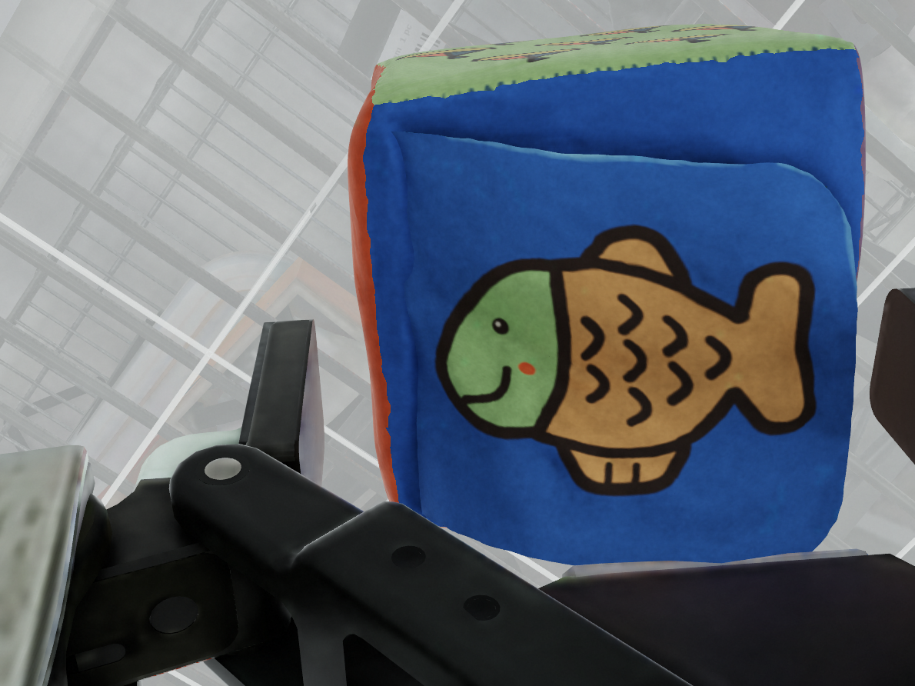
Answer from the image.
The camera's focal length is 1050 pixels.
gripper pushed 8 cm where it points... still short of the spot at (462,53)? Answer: no
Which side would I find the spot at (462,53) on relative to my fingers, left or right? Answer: left
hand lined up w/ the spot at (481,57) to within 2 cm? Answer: no
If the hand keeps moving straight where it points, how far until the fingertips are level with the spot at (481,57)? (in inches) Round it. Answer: 1 in
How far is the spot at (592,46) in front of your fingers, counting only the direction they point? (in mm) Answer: 27 mm
